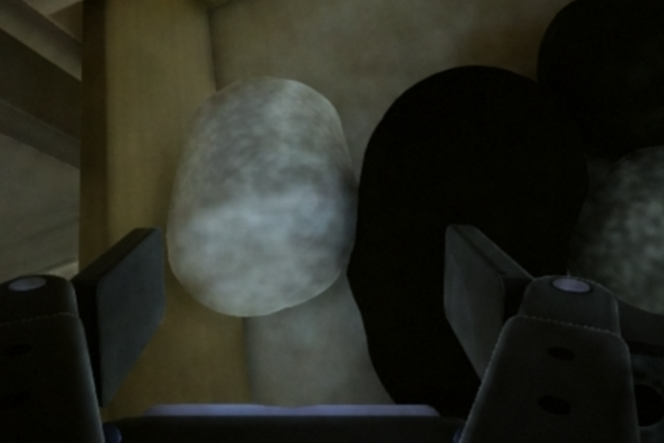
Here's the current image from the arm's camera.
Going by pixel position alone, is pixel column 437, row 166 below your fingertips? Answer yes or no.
no

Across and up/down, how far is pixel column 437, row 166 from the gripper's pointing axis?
3.7 centimetres right, 2.0 centimetres up

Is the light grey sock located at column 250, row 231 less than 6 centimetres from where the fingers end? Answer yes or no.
yes

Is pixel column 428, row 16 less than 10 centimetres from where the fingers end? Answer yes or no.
no

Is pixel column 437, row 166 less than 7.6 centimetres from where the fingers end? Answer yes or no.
yes

